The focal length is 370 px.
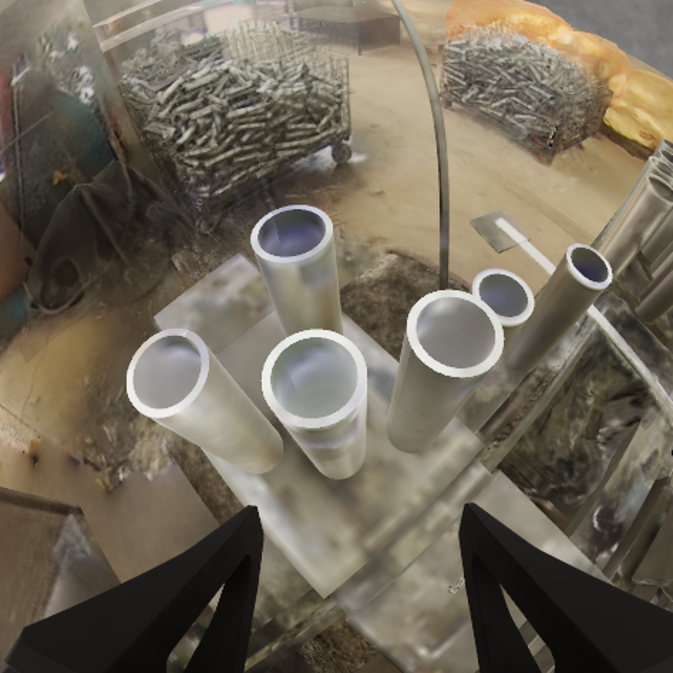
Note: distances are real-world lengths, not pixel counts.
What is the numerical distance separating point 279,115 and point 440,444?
1.78 metres

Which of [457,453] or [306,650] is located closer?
[457,453]

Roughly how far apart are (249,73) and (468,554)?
200.7 cm

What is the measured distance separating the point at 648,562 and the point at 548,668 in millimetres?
181

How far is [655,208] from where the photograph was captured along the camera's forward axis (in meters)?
0.32

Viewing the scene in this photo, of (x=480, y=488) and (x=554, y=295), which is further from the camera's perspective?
(x=480, y=488)

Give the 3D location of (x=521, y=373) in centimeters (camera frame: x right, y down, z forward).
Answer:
(20.7, 3.9, 37.3)

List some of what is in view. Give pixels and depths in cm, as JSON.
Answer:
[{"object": "wire basket", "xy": [221, 131], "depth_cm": 140.3}]

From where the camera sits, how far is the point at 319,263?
0.634 feet

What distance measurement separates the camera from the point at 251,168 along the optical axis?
1.71 metres

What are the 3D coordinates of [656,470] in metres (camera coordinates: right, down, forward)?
(0.414, 0.163, 0.321)

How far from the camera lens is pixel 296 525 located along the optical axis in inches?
10.60

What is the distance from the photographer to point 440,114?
0.28 meters

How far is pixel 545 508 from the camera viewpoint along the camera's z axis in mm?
401

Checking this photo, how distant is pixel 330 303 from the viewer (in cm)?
23.1

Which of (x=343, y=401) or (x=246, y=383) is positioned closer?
(x=343, y=401)

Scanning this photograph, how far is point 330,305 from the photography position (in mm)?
232

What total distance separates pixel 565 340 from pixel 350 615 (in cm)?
41.8
